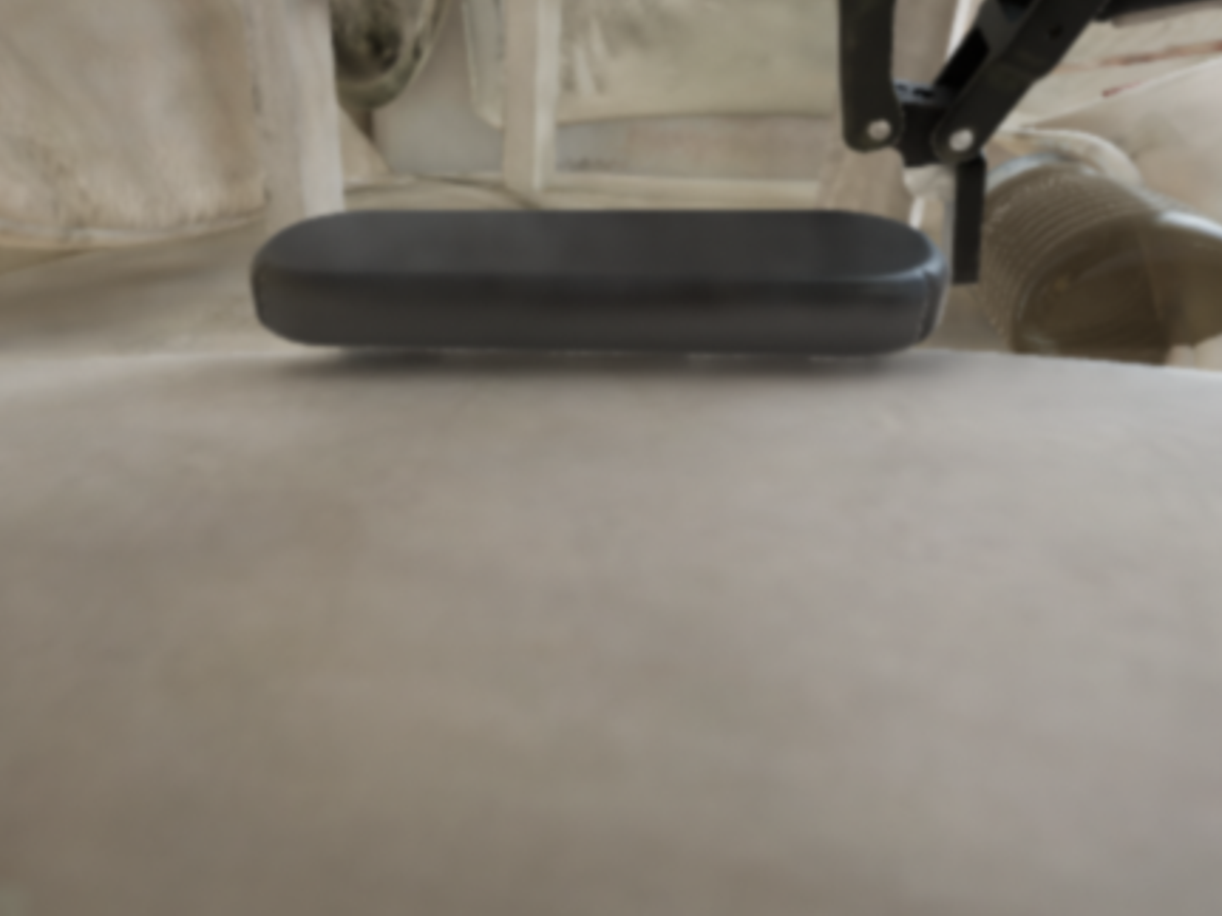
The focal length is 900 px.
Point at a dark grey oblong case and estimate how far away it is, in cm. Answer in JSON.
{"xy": [313, 290], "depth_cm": 13.9}
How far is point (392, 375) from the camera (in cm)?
14.0
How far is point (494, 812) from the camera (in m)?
0.072
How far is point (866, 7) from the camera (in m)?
0.205
